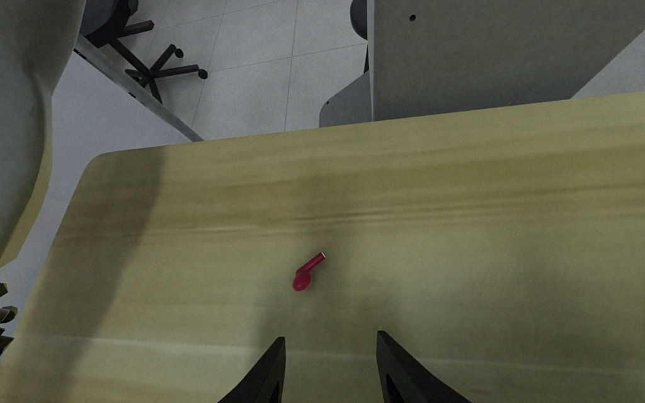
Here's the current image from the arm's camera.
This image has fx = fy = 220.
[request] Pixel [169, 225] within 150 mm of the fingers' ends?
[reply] nope
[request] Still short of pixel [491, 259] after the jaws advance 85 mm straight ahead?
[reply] nope
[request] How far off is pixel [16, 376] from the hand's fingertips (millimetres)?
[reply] 300
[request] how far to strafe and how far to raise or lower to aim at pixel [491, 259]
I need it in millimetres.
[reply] right: 111 / up: 13
